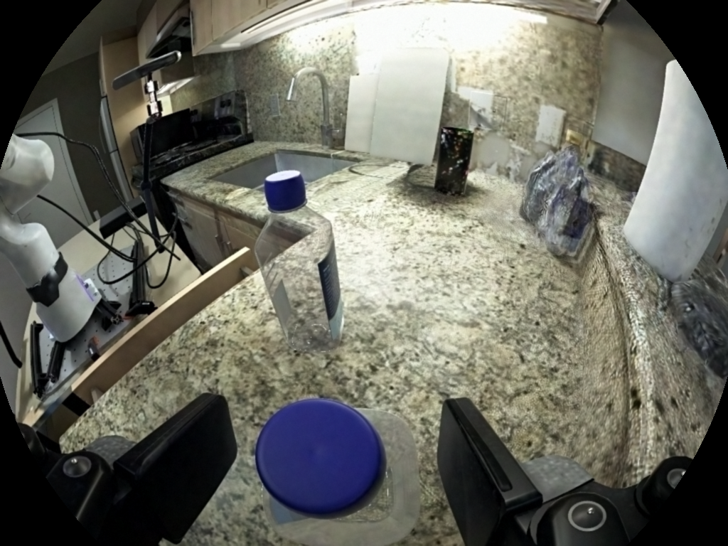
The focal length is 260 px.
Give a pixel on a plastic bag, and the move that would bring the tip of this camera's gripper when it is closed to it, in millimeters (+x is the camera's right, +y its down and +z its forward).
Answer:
(567,207), offset (359, -156, 283)

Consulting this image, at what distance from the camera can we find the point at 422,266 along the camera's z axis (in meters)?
0.382

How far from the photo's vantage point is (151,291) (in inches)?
17.74

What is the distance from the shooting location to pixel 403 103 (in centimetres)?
72.8

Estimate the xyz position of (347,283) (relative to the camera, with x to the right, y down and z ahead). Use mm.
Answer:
(-23, 14, 356)

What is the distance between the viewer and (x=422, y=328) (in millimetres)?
294

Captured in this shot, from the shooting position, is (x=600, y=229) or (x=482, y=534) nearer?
(x=482, y=534)

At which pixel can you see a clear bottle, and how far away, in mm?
[314,327], 236 mm

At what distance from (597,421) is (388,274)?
0.320m

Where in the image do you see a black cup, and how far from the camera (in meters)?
[453, 172], 0.545 meters

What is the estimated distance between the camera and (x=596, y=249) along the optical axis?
0.985 ft

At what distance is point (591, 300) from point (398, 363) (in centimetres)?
29.8

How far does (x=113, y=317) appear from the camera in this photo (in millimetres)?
357

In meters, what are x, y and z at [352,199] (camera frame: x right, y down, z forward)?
(-0.025, -0.166, 0.572)

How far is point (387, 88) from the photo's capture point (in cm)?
72.7

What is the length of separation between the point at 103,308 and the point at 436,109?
1.044 meters

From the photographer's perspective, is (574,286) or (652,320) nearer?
(652,320)

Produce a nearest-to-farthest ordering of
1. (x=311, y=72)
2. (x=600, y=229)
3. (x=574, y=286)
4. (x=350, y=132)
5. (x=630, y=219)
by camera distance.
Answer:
(x=630, y=219) < (x=600, y=229) < (x=574, y=286) < (x=311, y=72) < (x=350, y=132)

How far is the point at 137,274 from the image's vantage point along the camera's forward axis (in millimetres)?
450

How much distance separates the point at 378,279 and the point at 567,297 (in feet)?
0.986

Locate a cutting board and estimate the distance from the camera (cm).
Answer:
(414, 124), 74.2 cm
